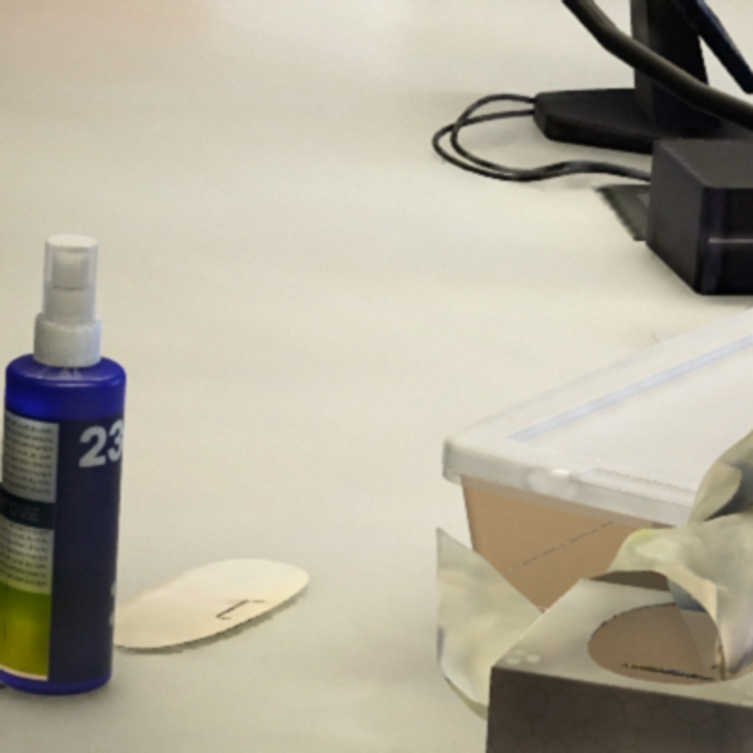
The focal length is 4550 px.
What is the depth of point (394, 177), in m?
2.877
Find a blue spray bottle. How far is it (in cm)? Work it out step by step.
Location: (44, 624)
Edge pixels: (52, 696), (66, 367)
Apparent span = sqrt((66 - 52)^2 + (696 - 367)^2) = 329 px
Actual span ≈ 14.1 cm
Distance from the camera = focal length * actual span / apparent span = 4550 * 14.1 / 329 = 195.0 cm
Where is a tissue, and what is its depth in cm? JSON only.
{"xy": [746, 586], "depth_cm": 161.4}
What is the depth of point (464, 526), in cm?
218.3
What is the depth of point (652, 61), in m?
0.823
